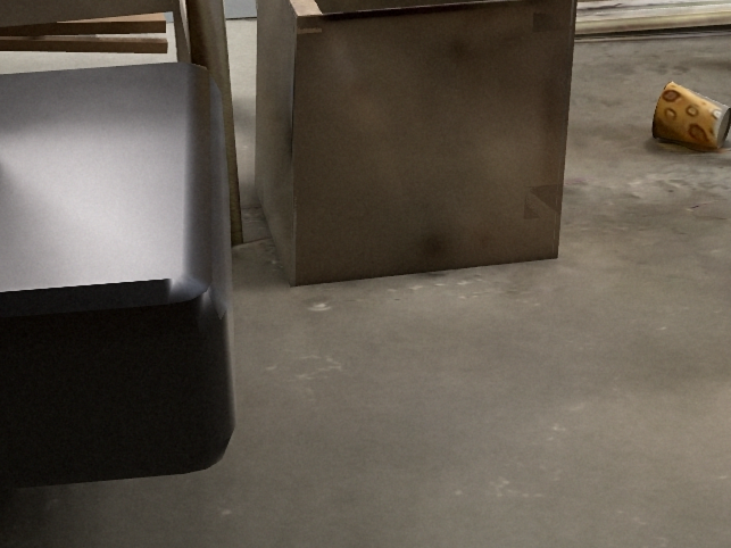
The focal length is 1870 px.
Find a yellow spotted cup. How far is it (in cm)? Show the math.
Pixel: (711, 127)
Edges: (684, 141), (700, 94)
Span in the image = sqrt((700 - 684)**2 + (141 - 94)**2) = 50 px
True span ~ 6.6 cm
Distance from the camera = focal length * true span / span in the image = 1870 * 6.6 / 50 = 246.8 cm
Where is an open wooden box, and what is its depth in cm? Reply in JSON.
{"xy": [450, 163], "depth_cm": 209.2}
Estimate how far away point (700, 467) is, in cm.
173.1
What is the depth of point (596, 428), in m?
1.801
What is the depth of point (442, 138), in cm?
207.9
